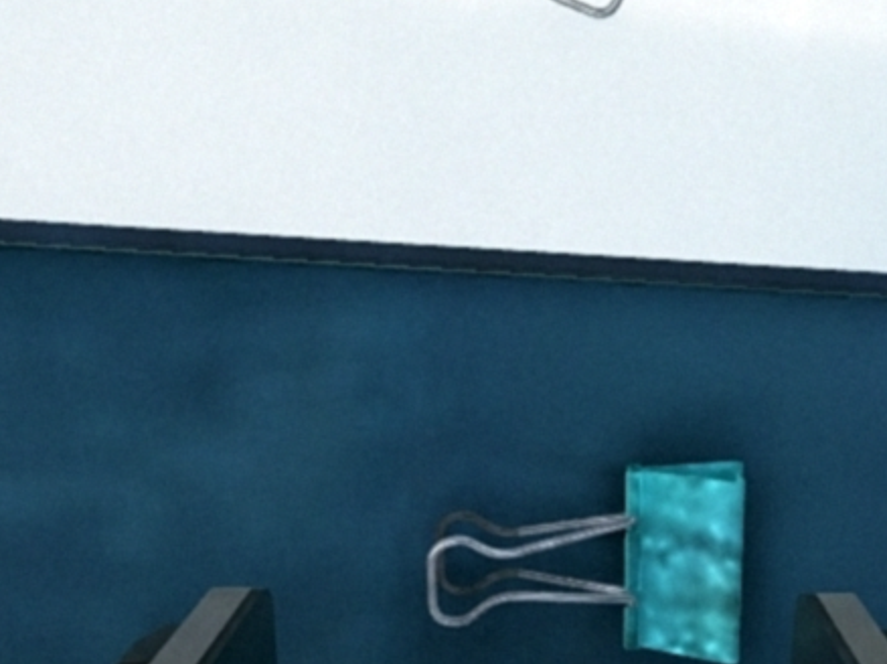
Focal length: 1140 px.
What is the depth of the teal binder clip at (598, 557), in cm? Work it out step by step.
Physical size ≈ 5.0 cm
Opposite edges: (429, 551), (741, 563)
Size in the image = sqrt((741 - 429)^2 + (563 - 551)^2) = 312 px
Depth = focal length * physical size / size in the image = 1140 * 5.0 / 312 = 18.3 cm
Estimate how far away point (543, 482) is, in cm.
19.7
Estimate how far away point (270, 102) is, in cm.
17.5
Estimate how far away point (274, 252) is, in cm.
18.0
